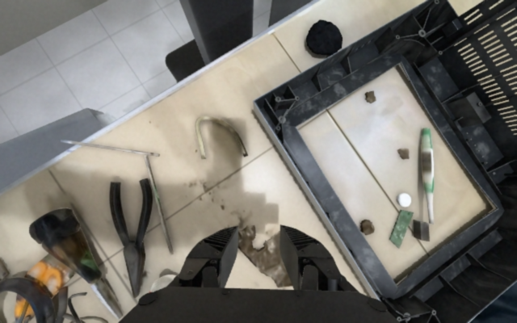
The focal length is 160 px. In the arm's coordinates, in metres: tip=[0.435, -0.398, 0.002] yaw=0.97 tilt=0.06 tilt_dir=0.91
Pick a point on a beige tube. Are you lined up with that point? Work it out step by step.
Beige tube: at (235, 132)
Going straight down, the gripper lands at: (255, 216)
Gap right in the image ≈ -0.031 m
Gap up in the image ≈ 0.127 m
Image right, in the arm's axes = (cos(yaw), sin(yaw)) = (cos(0.97), sin(0.97)) = (0.565, 0.825)
Image up, in the arm's axes = (-sin(yaw), cos(yaw)) = (-0.825, 0.565)
Move = gap right · image right + gap up · image up = -0.031 · (0.565, 0.825) + 0.127 · (-0.825, 0.565) = (-0.122, 0.046) m
Target = tip + move = (0.435, -0.398) + (-0.122, 0.046) = (0.313, -0.352) m
Distance to move = √((-0.122)² + 0.046²) = 0.130 m
Lined up (within 0.02 m)? 0.130 ≥ 0.02, so no
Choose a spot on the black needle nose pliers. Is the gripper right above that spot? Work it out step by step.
Black needle nose pliers: at (132, 263)
Going straight down, the gripper lands at: (255, 216)
Gap right in the image ≈ -0.169 m
Gap up in the image ≈ -0.058 m
Image right, in the arm's axes = (cos(yaw), sin(yaw)) = (cos(0.97), sin(0.97)) = (0.565, 0.825)
Image up, in the arm's axes = (-sin(yaw), cos(yaw)) = (-0.825, 0.565)
Move = gap right · image right + gap up · image up = -0.169 · (0.565, 0.825) + (-0.058) · (-0.825, 0.565) = (-0.048, -0.172) m
Target = tip + move = (0.435, -0.398) + (-0.048, -0.172) = (0.387, -0.570) m
Distance to move = √((-0.048)² + (-0.172)²) = 0.179 m
Lined up (within 0.02 m)? 0.179 ≥ 0.02, so no
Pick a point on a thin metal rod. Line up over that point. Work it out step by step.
Thin metal rod: at (162, 216)
Going straight down, the gripper lands at: (255, 216)
Gap right in the image ≈ -0.134 m
Gap up in the image ≈ 0.004 m
Image right, in the arm's axes = (cos(yaw), sin(yaw)) = (cos(0.97), sin(0.97)) = (0.565, 0.825)
Image up, in the arm's axes = (-sin(yaw), cos(yaw)) = (-0.825, 0.565)
Move = gap right · image right + gap up · image up = -0.134 · (0.565, 0.825) + 0.004 · (-0.825, 0.565) = (-0.079, -0.108) m
Target = tip + move = (0.435, -0.398) + (-0.079, -0.108) = (0.356, -0.506) m
Distance to move = √((-0.079)² + (-0.108)²) = 0.134 m
Lined up before moving (within 0.02 m)? 0.134 ≥ 0.02, so no
